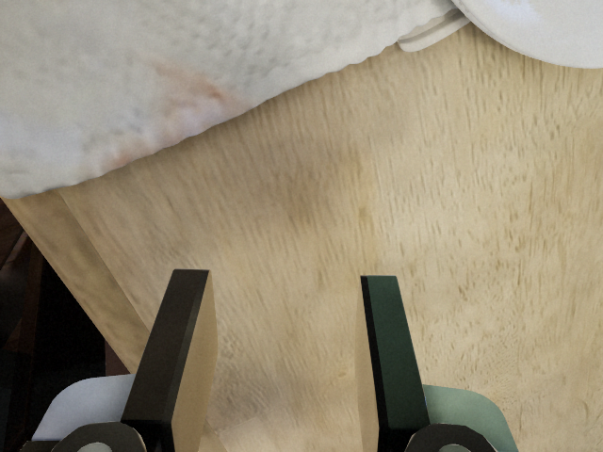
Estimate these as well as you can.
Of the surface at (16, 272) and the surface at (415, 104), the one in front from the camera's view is the surface at (415, 104).
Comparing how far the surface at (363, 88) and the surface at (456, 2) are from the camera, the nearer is the surface at (456, 2).
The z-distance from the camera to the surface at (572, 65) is 0.161 m.
